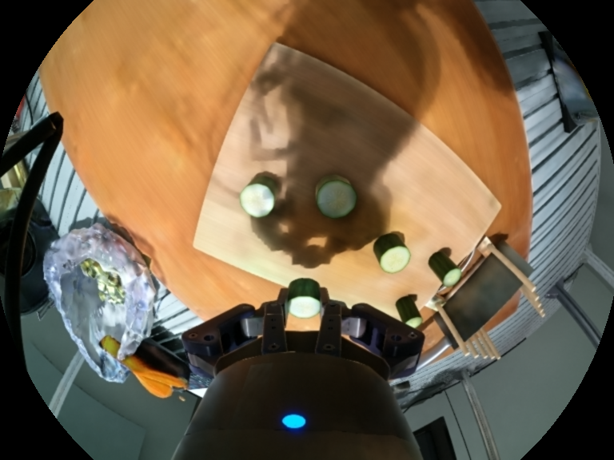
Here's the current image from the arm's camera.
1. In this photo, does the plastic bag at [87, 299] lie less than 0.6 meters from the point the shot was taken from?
Yes.
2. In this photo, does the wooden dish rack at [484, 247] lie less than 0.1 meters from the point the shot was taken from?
No.
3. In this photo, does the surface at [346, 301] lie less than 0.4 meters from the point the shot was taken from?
Yes.
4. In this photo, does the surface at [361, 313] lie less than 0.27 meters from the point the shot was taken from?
Yes.
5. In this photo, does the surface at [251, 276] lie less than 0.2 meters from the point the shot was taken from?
No.
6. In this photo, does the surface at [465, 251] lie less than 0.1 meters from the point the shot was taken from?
No.
